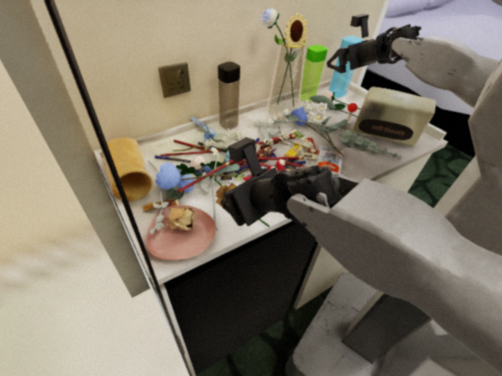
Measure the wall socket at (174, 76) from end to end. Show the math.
Physical size ≈ 8.7 cm
Edge pixels: (172, 64), (178, 94)
Apparent size = √((178 - 172)² + (94 - 64)²) = 31 px
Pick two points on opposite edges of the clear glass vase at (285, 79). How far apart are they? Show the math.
Physical size ≈ 20.1 cm
Edge pixels: (282, 112), (290, 46)
Apparent size = √((290 - 282)² + (112 - 46)²) = 66 px
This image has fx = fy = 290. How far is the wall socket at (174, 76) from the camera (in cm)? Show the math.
Distance = focal length × physical size / apparent size = 290 × 8.7 / 31 = 81.4 cm
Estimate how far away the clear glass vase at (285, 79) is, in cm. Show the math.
Distance = focal length × physical size / apparent size = 290 × 20.1 / 66 = 88.3 cm
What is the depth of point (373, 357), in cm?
104.2
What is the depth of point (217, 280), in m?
0.745
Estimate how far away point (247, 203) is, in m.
0.498
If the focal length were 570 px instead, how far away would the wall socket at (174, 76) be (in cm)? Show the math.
Distance = focal length × physical size / apparent size = 570 × 8.7 / 31 = 160.0 cm
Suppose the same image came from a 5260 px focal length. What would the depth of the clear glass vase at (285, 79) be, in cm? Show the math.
Distance = focal length × physical size / apparent size = 5260 × 20.1 / 66 = 1601.9 cm
